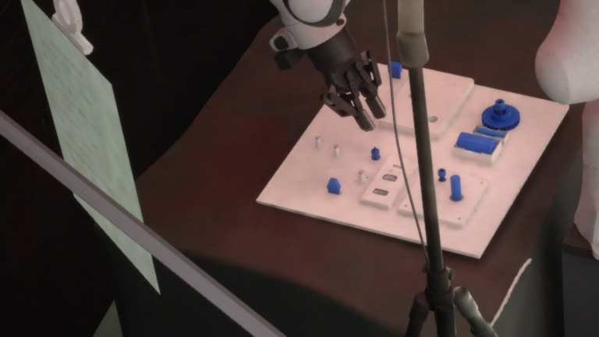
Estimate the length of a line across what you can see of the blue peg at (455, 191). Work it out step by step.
Physical size ≈ 4.4 cm
Endpoints: (454, 174), (456, 201)
Size in pixels = sqrt((456 - 454)^2 + (201 - 174)^2) = 27 px
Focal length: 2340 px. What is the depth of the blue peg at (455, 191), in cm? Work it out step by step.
Depth = focal length * physical size / size in pixels = 2340 * 4.4 / 27 = 381.3 cm
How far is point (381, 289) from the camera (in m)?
3.548
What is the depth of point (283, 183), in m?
3.742
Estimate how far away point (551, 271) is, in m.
3.735
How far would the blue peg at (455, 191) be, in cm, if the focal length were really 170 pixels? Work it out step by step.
Depth = focal length * physical size / size in pixels = 170 * 4.4 / 27 = 27.7 cm
